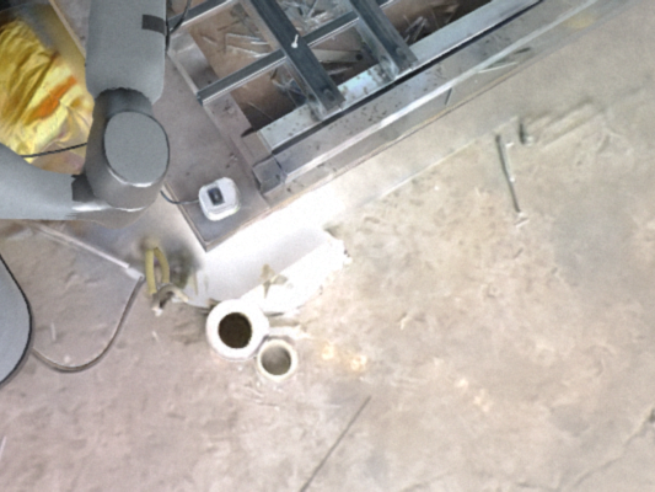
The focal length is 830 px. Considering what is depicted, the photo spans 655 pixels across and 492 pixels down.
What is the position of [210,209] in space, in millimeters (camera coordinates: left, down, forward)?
(177, -55, 1251)

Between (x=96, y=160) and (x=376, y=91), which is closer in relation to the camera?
(x=96, y=160)

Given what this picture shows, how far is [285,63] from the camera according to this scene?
4.306 ft

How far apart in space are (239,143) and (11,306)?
67.1 centimetres

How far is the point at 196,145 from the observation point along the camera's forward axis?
4.307ft

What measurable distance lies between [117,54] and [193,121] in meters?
0.308

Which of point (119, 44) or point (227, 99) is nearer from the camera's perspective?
point (119, 44)

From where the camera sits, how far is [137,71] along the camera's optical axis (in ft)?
3.343

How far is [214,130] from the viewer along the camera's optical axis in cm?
132.5

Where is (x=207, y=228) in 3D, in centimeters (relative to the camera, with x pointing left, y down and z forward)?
(18.6, -2.8, 127.9)

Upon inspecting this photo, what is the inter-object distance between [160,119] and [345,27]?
33.3cm

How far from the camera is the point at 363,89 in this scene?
1.342m

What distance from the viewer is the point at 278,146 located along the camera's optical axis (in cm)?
129.2

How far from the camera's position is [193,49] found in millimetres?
1315

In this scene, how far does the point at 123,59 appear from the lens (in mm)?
1020

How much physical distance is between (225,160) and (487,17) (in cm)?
51.4

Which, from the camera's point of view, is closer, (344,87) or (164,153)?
(164,153)
